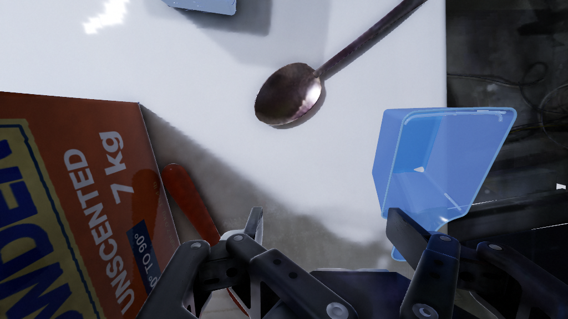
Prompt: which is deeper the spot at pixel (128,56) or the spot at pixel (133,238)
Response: spot at pixel (128,56)

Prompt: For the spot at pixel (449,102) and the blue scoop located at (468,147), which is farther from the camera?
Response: spot at pixel (449,102)

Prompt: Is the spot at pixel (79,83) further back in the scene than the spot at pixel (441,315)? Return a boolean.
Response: true

